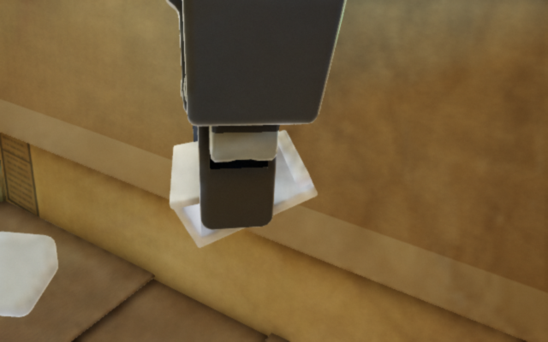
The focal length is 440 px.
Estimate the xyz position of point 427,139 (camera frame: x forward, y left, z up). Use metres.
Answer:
(0.201, -0.070, 0.014)

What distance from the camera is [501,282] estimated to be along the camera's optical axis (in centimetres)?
20.3

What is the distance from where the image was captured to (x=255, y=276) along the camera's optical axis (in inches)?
11.22

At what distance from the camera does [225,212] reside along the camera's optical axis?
0.130m

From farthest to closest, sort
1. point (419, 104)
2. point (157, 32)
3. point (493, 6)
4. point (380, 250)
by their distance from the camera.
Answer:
point (157, 32) → point (380, 250) → point (419, 104) → point (493, 6)

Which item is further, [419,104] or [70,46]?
[70,46]

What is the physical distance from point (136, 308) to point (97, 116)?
0.134 meters

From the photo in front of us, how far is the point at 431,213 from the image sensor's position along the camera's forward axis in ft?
0.686

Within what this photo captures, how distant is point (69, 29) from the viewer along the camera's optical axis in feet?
0.931

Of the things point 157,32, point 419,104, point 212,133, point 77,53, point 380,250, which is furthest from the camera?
point 77,53

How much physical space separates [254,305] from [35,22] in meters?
0.241

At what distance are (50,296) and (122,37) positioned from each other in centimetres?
18.0

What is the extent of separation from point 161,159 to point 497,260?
0.640 feet

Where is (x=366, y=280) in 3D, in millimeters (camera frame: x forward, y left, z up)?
(247, -52, -61)

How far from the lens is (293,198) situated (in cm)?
13.8

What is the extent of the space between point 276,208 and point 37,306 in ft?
0.757

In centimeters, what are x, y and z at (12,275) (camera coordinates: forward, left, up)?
(23.3, 13.9, -5.6)

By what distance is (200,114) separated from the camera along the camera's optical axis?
8.5cm

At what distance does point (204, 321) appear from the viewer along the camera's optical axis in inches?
11.88

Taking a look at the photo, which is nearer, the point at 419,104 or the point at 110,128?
the point at 419,104

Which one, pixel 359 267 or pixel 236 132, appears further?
pixel 359 267

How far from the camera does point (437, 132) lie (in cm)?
19.8
